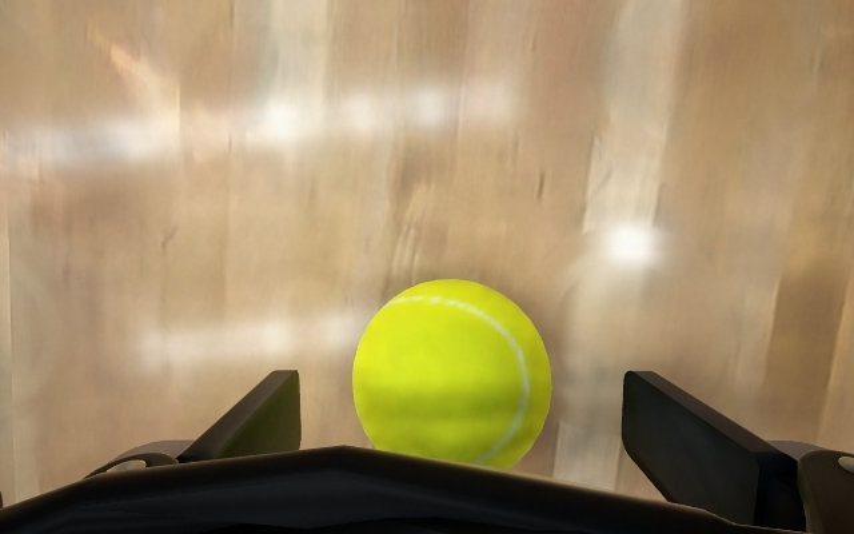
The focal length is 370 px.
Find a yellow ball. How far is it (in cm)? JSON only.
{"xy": [477, 391], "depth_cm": 9.3}
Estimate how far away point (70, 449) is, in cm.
16.1
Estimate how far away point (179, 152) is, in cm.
14.8
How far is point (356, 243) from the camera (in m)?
0.150
